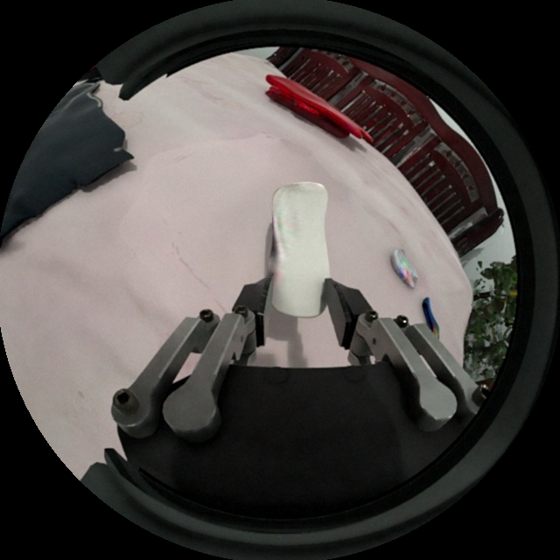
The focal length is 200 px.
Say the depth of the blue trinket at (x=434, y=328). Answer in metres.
0.335 metres

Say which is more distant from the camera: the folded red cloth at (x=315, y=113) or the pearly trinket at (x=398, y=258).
the folded red cloth

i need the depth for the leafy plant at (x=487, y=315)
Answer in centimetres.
43.7 centimetres

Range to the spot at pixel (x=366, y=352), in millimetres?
72 millimetres

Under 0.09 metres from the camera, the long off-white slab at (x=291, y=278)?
nope

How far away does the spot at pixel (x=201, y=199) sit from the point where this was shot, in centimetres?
23.0 centimetres

